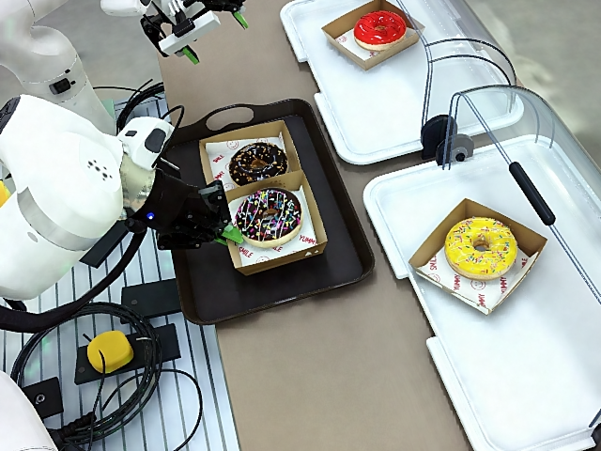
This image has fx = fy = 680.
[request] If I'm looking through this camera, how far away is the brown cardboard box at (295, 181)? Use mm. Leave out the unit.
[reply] 997
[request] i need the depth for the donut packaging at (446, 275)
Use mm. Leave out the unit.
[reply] 924
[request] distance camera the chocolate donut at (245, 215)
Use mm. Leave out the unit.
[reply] 947
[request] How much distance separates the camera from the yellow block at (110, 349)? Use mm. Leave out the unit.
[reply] 1036
